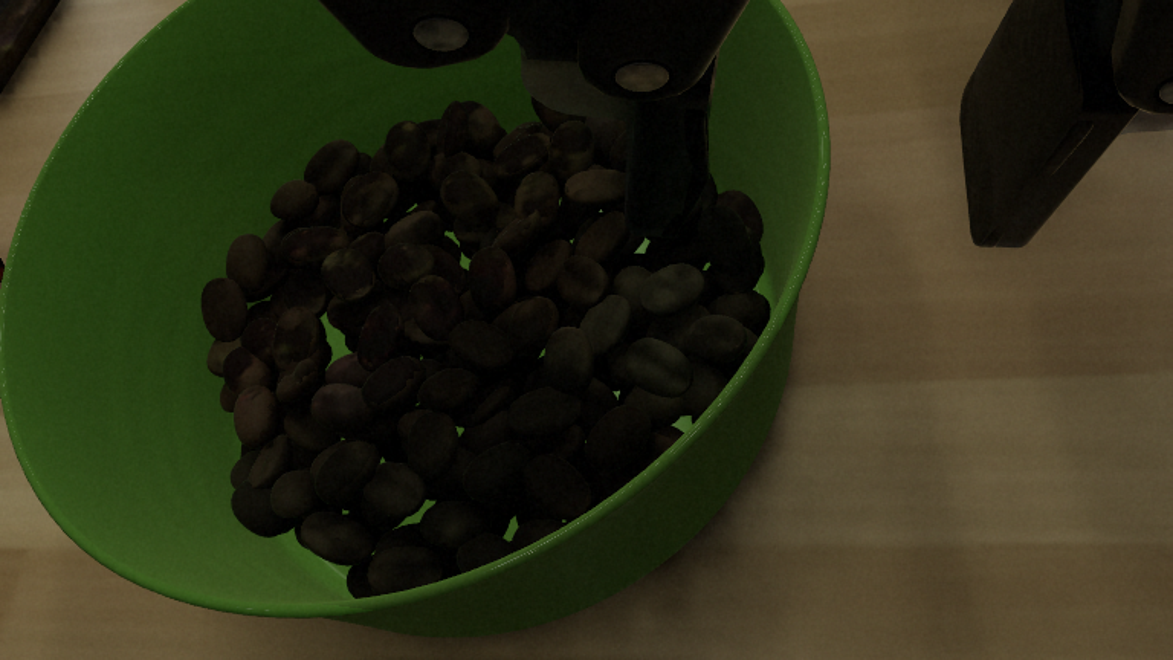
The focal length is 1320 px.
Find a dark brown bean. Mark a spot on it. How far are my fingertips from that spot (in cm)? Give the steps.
Where the fingertips would meet: pixel (821, 175), depth ≈ 16.8 cm
Dark brown bean: pixel (390, 482), depth ≈ 19.2 cm
Ahead = object depth − fingertip depth = 19.2 − 16.8 = 2.4 cm
Right of the fingertips ≈ -5.9 cm
Down from the fingertips ≈ 4.2 cm
Distance = √(ahead² + right² + down²) = √(2.4² + (-5.9)² + 4.2²) = 7.6 cm
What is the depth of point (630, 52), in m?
0.117
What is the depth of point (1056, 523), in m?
0.181
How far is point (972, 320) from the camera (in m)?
0.201
